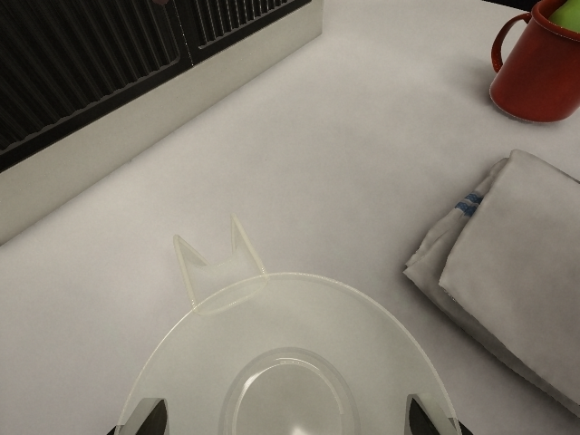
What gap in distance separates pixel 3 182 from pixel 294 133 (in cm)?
22.9

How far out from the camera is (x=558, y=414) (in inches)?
5.83

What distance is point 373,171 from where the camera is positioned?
0.248 m

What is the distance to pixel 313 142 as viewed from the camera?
27.1cm

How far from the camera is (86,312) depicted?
18.0cm

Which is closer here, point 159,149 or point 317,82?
point 159,149

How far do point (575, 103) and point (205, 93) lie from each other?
0.358 m

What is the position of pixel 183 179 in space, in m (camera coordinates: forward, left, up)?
(0.244, 0.094, 0.033)

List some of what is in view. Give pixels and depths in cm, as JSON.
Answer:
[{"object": "clear jug", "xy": [234, 326], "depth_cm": 10.6}]

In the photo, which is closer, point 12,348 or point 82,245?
point 12,348

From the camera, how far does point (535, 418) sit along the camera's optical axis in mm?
147

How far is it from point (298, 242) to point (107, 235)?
0.483ft

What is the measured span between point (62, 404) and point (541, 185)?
1.133ft

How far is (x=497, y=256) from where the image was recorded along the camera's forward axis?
0.173 m

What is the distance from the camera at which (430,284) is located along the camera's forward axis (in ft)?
0.573

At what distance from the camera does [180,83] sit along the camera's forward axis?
261mm

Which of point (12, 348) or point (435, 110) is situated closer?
point (12, 348)

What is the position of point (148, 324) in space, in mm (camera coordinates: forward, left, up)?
(175, 90, -68)
